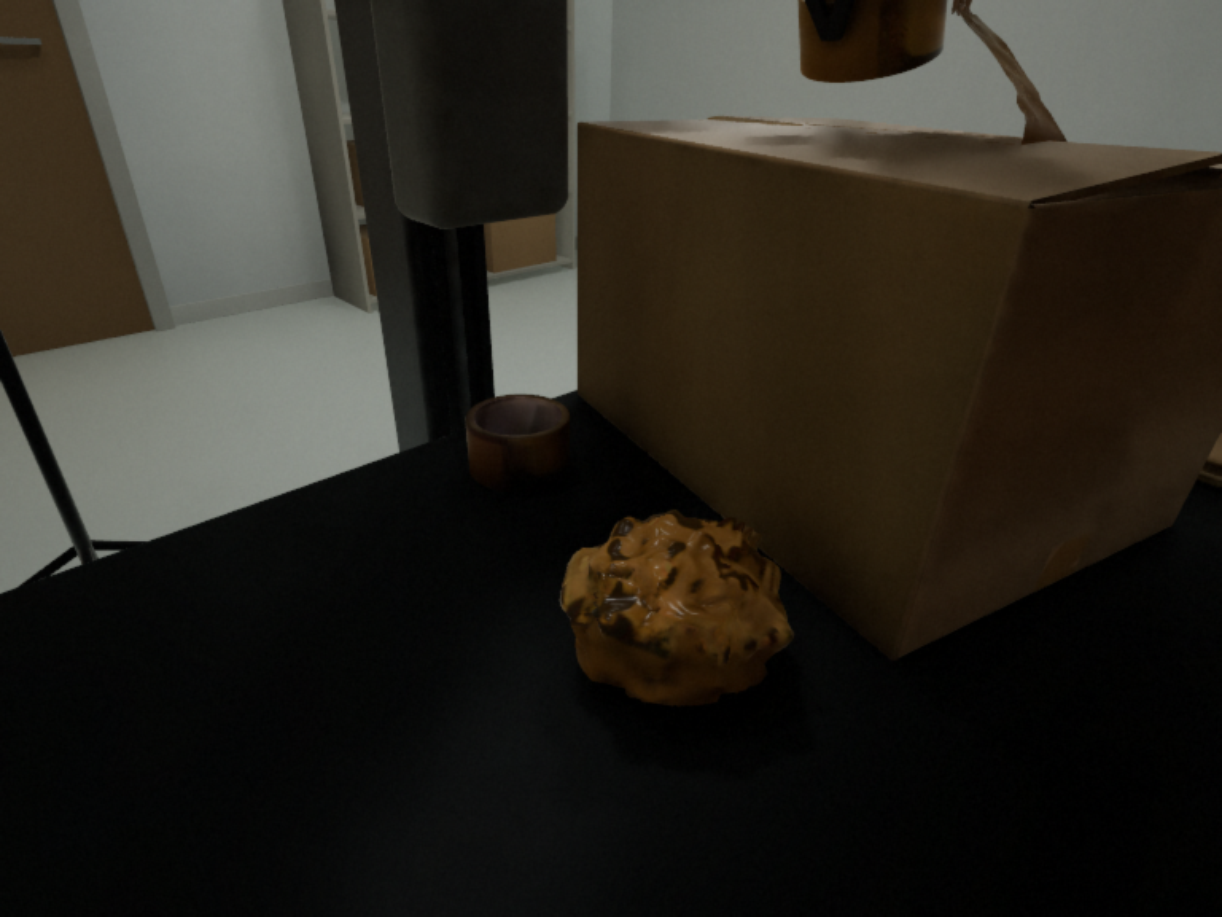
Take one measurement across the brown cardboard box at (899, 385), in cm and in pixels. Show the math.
True size: about 32.4 cm
Edge pixels: (899, 124), (899, 657)
Size in pixels = 657 - 124 = 533 px
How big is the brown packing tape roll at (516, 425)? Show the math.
True size: about 8.0 cm
Edge pixels: (467, 443), (569, 443)
Size in pixels = 569 - 467 = 102 px
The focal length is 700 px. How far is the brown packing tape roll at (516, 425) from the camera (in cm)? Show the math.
Depth = focal length * true size / size in pixels = 700 * 8.0 / 102 = 54.9 cm
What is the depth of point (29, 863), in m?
0.290
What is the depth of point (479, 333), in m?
0.862
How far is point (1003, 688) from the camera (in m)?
0.386
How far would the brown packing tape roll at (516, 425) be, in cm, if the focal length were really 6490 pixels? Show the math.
Depth = focal length * true size / size in pixels = 6490 * 8.0 / 102 = 509.0 cm
